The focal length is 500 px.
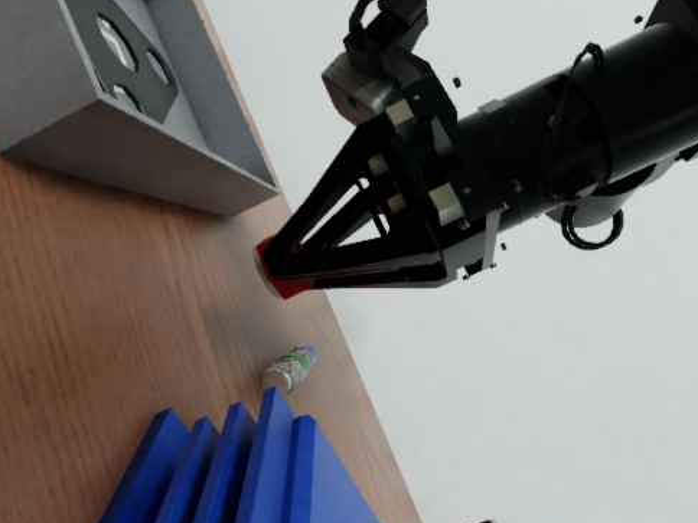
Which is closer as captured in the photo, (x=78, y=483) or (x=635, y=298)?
(x=78, y=483)

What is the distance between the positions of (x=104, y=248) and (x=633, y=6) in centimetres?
62.5

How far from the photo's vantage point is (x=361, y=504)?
183 mm

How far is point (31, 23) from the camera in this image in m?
0.17

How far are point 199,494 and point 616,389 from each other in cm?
49.5

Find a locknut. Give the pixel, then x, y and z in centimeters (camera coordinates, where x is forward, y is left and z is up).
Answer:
(297,285), at (23.9, 2.4, -1.2)

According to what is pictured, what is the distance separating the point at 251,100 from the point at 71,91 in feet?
1.64

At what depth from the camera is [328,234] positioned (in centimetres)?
26.1

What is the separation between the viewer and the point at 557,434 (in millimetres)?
526

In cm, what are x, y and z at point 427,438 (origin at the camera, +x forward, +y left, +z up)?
(55.1, -8.8, -19.7)

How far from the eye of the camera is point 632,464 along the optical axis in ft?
1.67

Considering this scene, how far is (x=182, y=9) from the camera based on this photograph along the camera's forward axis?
38.3cm

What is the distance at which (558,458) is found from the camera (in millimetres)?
523

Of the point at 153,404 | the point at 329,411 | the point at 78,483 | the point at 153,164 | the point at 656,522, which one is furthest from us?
the point at 656,522

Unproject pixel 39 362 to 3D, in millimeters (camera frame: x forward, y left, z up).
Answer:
(150, 93, -30)

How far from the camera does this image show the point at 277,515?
0.445ft

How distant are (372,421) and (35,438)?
424 millimetres

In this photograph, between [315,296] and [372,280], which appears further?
[315,296]
